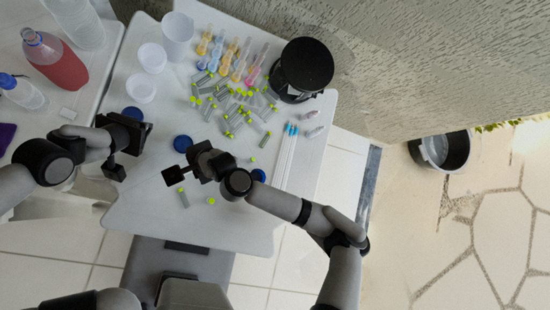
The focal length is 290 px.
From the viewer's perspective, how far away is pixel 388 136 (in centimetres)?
183.9

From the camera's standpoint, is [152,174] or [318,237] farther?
[152,174]

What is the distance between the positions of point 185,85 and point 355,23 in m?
0.589

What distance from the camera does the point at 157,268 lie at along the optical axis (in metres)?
1.288

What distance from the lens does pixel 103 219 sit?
2.732 feet

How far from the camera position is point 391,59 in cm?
107.5

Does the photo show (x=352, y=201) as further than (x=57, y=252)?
Yes

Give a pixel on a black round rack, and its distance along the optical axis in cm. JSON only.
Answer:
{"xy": [303, 70], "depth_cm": 92.9}

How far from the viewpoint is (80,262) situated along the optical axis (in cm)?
137.0

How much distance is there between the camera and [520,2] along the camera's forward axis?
72.3 centimetres

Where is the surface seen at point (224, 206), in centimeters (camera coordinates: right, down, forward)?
(-16.3, 16.6, 94.5)

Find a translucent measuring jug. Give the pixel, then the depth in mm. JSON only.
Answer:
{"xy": [172, 38], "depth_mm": 923}

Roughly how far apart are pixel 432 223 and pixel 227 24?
1.888 m

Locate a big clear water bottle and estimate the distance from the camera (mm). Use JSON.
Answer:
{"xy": [82, 19], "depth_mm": 707}

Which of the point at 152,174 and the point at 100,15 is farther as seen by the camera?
the point at 100,15

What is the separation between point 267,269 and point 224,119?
101.9 cm

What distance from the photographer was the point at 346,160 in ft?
6.231

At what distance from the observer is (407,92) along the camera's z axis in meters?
1.267

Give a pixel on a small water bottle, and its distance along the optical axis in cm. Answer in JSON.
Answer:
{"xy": [37, 98], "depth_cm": 74.0}

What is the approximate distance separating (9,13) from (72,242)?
3.276 ft

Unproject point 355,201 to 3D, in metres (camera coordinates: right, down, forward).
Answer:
(0.517, 0.299, 1.882)

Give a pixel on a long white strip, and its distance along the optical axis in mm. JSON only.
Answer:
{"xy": [283, 163], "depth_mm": 1013}
